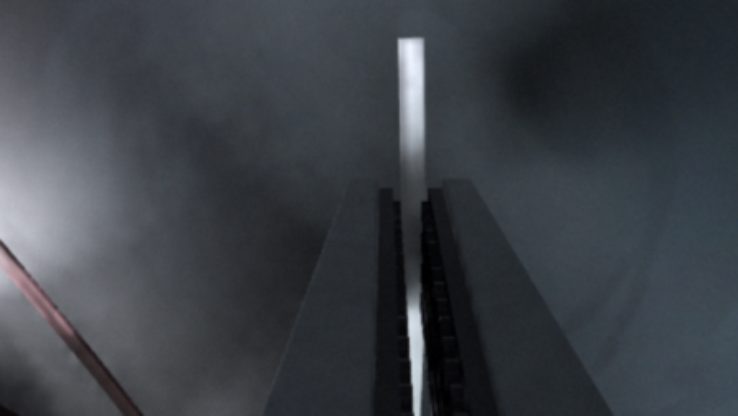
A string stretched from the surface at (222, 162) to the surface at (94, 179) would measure 25 mm.
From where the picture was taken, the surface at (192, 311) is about 151 mm away.
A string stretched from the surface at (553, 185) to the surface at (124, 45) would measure 84 mm.
